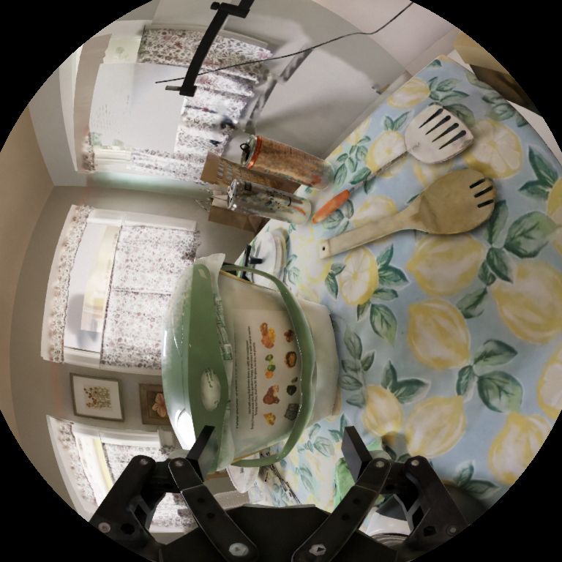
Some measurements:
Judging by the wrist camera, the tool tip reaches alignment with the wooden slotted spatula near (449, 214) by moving up.
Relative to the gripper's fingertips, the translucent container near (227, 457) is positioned 2.4 inches to the left, 3.7 inches down and 2.3 inches forward.
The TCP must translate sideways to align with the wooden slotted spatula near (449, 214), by 6.7 inches to the right.
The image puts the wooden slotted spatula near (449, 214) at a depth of 6.3 inches.
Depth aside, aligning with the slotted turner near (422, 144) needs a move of 6.7 inches to the right and 10.8 inches up.
